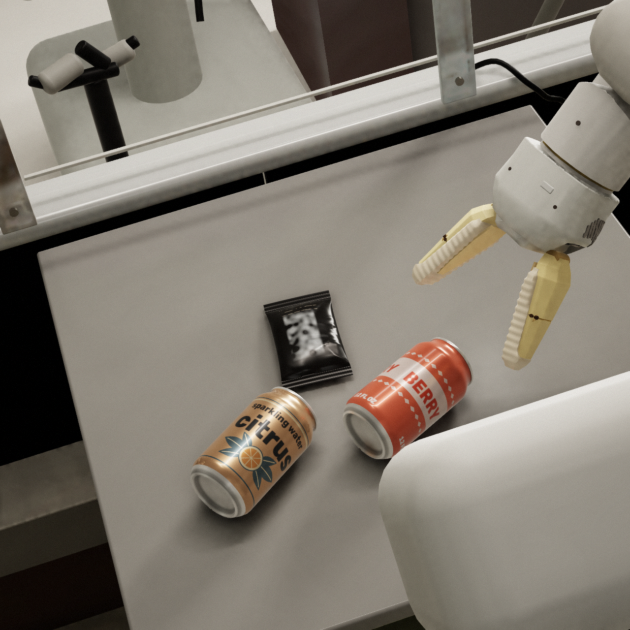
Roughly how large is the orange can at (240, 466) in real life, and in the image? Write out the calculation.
Real size ~ 12.8 cm
Endpoints: (205, 504), (304, 399)
Apparent size = sqrt((304 - 205)**2 + (504 - 399)**2) = 144 px
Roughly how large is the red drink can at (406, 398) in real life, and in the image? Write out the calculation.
Real size ~ 12.7 cm
Endpoints: (353, 442), (463, 353)
Apparent size = sqrt((463 - 353)**2 + (442 - 353)**2) = 141 px
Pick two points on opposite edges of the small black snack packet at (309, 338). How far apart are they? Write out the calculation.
Real size ~ 6.4 cm
Endpoints: (275, 347), (339, 332)
Apparent size = sqrt((339 - 275)**2 + (347 - 332)**2) = 66 px
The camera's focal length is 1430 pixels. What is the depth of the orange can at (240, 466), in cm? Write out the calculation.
Distance from the camera = focal length * real size / apparent size = 1430 * 12.8 / 144 = 127.1 cm
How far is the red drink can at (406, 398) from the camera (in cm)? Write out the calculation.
Distance from the camera = focal length * real size / apparent size = 1430 * 12.7 / 141 = 128.8 cm
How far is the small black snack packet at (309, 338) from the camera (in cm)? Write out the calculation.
Distance from the camera = focal length * real size / apparent size = 1430 * 6.4 / 66 = 138.7 cm
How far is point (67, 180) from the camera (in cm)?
165.9
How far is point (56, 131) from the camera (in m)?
2.750
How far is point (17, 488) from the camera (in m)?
1.880
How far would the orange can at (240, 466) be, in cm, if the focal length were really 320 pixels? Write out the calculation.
Distance from the camera = focal length * real size / apparent size = 320 * 12.8 / 144 = 28.4 cm
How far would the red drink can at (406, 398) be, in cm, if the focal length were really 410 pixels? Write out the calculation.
Distance from the camera = focal length * real size / apparent size = 410 * 12.7 / 141 = 36.9 cm
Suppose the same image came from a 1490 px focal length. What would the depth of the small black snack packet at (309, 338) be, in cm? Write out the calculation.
Distance from the camera = focal length * real size / apparent size = 1490 * 6.4 / 66 = 144.5 cm
